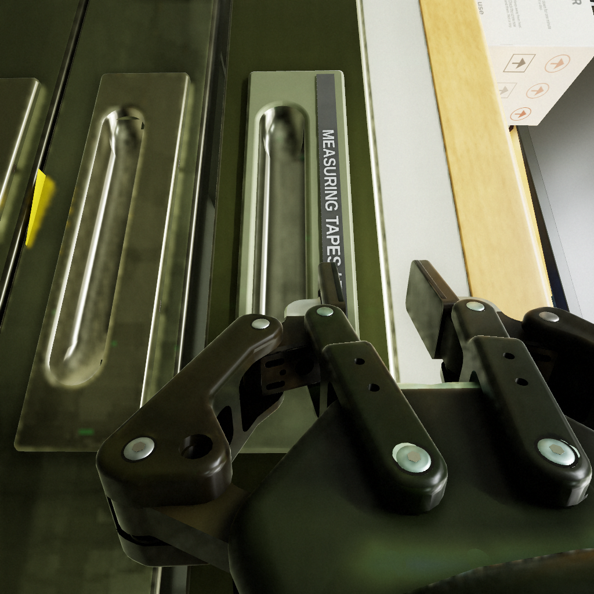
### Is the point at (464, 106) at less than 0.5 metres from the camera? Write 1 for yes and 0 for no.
1

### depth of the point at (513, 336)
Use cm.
11.7 centimetres

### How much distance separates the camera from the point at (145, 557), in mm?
80 millimetres

